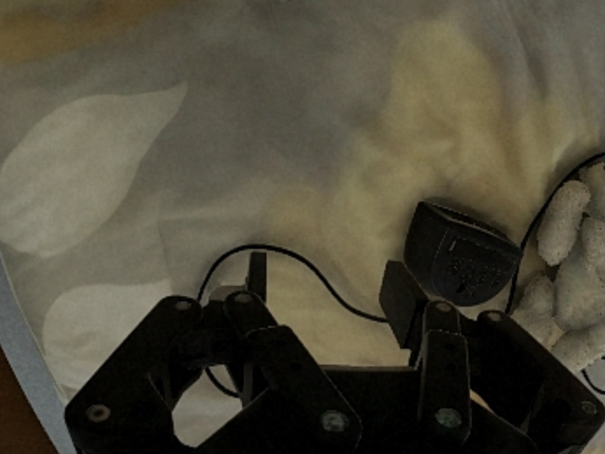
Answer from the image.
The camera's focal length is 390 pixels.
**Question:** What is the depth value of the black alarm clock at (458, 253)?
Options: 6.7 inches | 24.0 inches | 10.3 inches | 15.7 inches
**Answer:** 10.3 inches

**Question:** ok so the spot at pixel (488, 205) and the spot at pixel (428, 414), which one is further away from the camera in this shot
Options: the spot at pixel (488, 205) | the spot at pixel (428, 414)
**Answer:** the spot at pixel (488, 205)

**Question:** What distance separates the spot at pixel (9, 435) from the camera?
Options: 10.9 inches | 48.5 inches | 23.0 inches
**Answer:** 48.5 inches

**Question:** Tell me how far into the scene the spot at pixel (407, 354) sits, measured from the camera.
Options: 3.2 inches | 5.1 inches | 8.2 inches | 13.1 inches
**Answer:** 13.1 inches

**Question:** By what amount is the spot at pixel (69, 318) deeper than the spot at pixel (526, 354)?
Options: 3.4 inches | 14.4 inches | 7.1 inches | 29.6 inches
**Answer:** 7.1 inches

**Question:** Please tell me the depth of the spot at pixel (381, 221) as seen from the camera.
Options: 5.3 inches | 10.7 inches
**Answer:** 10.7 inches

